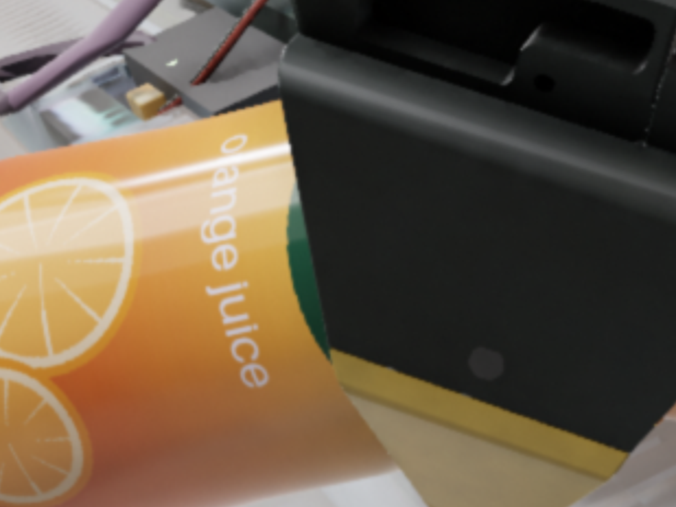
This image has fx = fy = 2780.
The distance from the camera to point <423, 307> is 314mm.
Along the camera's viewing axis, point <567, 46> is 302mm out.
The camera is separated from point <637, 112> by 302mm.
